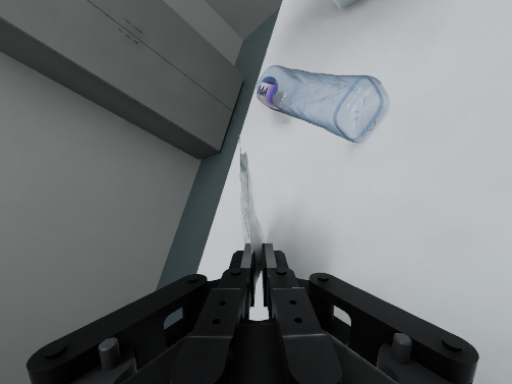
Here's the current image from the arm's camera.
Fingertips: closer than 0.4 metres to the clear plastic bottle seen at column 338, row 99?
Yep
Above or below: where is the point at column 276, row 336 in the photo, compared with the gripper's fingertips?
Below
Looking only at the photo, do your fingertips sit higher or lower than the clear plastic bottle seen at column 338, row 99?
Lower
